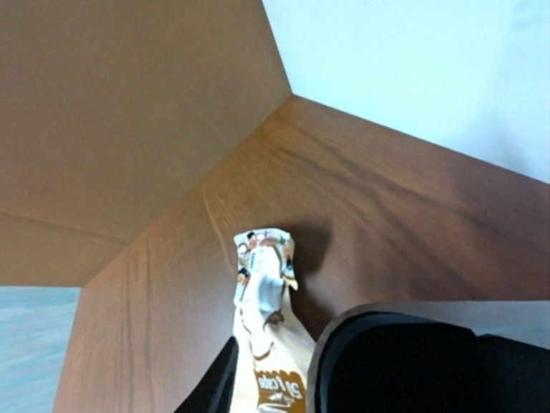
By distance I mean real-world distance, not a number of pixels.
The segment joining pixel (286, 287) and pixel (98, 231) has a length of 48 cm.
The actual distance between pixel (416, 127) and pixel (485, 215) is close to 14 cm.
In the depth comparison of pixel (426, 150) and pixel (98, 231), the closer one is pixel (426, 150).
